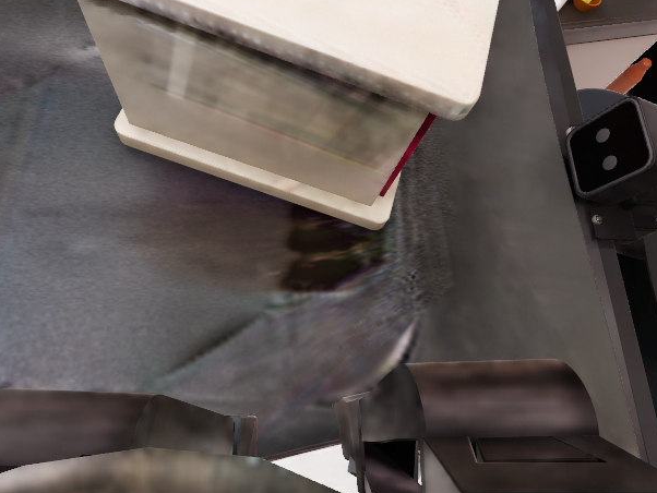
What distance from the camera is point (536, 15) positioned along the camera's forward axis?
336 mm

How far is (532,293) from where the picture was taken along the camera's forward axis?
24.6cm

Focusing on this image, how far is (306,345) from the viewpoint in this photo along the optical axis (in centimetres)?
21.4

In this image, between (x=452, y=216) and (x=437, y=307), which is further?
(x=452, y=216)

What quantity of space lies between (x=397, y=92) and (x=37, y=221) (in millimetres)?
179

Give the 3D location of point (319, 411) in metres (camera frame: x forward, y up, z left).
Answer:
(0.204, -0.076, 0.004)

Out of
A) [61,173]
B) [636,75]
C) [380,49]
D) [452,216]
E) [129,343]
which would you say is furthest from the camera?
[636,75]

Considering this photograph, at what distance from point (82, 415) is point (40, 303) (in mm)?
180

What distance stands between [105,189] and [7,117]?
2.53 inches

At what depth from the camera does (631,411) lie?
23.9 centimetres

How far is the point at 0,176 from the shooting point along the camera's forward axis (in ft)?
0.713

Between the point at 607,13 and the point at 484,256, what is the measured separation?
2.436 feet

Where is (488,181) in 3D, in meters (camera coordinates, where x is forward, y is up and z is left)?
(0.267, 0.039, -0.096)

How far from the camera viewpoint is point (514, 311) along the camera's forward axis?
0.240 metres

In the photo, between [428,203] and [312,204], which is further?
[428,203]

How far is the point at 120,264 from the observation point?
21.2 cm

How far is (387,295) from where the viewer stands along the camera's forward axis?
0.231m

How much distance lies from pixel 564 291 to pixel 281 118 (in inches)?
7.21

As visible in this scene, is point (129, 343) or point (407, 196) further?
point (407, 196)

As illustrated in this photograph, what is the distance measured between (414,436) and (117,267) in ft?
0.633

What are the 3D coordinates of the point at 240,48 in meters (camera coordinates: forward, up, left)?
(0.156, 0.069, 0.031)

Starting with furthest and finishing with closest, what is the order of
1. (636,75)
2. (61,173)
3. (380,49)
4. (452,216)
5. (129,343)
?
(636,75)
(452,216)
(61,173)
(129,343)
(380,49)

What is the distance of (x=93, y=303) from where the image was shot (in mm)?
204
